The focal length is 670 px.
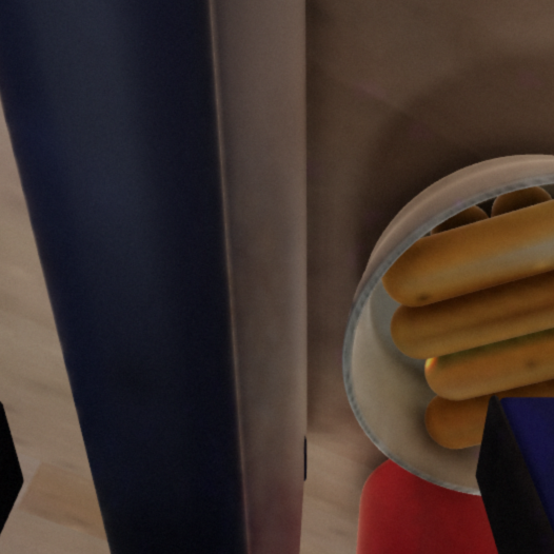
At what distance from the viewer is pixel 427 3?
0.622 ft

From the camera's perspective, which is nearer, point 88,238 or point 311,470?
point 88,238

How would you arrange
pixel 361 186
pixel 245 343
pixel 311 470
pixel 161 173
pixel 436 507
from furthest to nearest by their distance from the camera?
pixel 311 470, pixel 436 507, pixel 361 186, pixel 245 343, pixel 161 173

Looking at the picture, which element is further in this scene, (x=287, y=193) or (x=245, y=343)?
(x=287, y=193)

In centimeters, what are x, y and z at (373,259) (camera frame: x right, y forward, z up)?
(2.7, 18.7, 0.5)

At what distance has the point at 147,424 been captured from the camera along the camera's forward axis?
0.077 m

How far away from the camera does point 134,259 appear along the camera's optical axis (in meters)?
0.066

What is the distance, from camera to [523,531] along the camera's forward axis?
93 millimetres

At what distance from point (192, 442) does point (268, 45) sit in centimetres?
5.8

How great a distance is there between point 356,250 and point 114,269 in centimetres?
16.9

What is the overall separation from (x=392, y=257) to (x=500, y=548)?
85 mm

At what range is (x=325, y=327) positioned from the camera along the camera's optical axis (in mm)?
247

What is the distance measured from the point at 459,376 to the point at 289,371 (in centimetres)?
6.7

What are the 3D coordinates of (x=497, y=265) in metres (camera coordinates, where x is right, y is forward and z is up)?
(0.060, 0.182, 0.003)

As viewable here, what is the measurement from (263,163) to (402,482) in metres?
0.190

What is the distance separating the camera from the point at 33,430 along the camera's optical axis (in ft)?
0.910

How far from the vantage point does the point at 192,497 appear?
83 millimetres

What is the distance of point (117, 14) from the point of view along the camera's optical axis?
0.180ft

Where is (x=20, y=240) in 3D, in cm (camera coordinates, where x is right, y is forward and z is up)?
(-8.8, 23.3, 1.2)

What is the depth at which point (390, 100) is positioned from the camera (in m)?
0.204

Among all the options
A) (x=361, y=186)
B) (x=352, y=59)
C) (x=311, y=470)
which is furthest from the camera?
(x=311, y=470)

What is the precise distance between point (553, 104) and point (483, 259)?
2.34 inches

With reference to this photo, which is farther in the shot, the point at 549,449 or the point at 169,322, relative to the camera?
the point at 549,449
